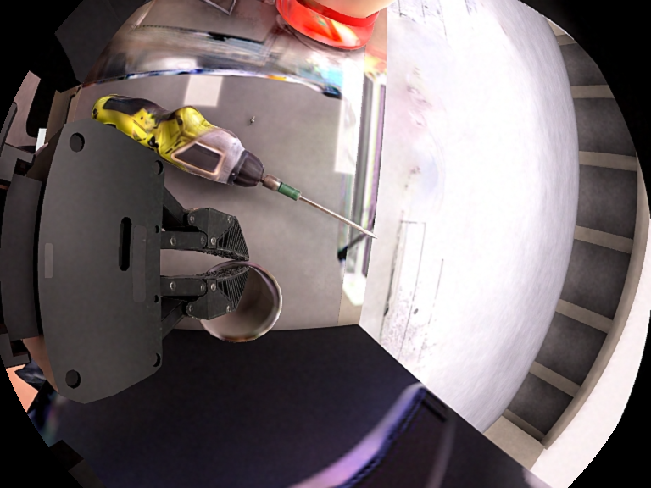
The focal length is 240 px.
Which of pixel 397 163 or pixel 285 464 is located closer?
pixel 285 464

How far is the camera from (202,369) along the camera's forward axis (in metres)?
0.20

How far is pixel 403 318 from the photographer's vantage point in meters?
1.82

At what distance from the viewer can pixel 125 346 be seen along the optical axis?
4.9 cm

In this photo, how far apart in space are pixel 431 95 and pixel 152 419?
2.14m

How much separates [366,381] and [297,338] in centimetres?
11.1

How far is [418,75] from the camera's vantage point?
1.41m

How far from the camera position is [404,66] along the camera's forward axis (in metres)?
1.35

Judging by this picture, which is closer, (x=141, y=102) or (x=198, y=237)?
(x=198, y=237)

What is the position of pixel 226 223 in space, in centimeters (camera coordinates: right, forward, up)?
(-6.6, 14.8, 1.4)

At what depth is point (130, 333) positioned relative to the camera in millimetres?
52

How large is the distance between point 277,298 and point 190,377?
123 mm

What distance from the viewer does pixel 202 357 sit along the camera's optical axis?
21.4 centimetres

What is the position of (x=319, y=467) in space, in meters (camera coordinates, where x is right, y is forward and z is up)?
(-0.004, 0.116, -0.160)

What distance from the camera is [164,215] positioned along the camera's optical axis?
0.10 metres

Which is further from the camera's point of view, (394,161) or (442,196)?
(442,196)

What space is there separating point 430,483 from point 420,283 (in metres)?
1.86
